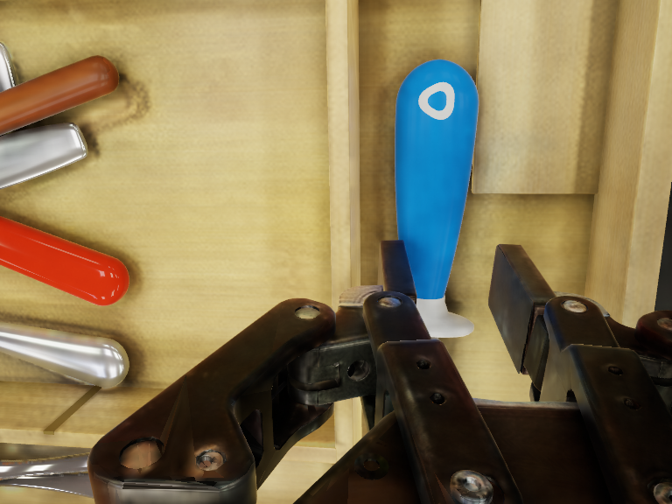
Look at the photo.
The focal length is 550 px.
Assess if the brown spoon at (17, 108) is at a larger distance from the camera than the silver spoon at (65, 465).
no
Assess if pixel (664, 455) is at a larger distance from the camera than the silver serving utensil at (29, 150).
no
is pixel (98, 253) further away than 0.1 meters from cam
yes
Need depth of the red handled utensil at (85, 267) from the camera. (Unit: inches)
around 7.5 inches
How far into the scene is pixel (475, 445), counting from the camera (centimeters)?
around 7.6 centimeters
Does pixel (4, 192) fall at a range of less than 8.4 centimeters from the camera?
no
